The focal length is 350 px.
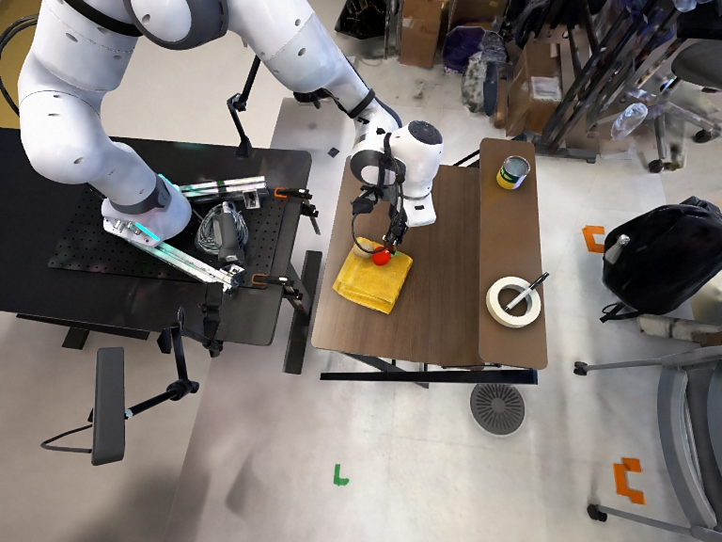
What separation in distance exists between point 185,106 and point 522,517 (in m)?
2.748

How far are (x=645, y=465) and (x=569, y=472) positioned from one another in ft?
1.023

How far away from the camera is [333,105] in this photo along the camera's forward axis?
2162mm

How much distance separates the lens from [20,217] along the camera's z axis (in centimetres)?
100.4

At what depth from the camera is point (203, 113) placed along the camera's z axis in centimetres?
215.8

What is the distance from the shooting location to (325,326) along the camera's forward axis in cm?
92.5

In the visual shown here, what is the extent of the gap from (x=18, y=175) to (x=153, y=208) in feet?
2.050

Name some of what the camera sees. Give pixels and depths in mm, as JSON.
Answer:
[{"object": "yellow towel", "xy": [359, 275], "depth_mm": 951}, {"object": "chair", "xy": [694, 486], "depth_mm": 985}]

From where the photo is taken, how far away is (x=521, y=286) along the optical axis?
2.615ft

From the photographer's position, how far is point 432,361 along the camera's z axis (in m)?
0.886

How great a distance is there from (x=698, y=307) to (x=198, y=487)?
2369 mm

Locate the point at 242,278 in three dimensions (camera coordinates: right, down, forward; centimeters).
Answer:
(-30.7, 1.8, 90.0)

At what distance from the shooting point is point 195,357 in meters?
1.603

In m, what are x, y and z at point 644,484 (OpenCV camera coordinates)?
(1.125, 0.845, 1.386)

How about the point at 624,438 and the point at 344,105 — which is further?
the point at 624,438

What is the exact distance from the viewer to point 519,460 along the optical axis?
1.424 m

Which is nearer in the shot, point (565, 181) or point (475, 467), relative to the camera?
point (475, 467)
